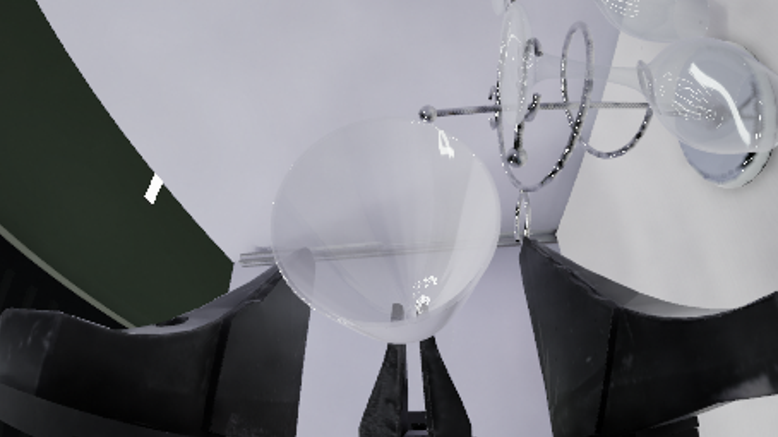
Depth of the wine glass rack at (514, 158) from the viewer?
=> Around 22.4 cm
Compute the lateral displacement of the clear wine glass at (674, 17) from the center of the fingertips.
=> Right 22.4 cm
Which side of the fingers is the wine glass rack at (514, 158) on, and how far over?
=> Right 6.4 cm
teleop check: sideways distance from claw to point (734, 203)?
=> Right 32.5 cm
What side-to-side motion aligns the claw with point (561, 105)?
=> Right 12.0 cm
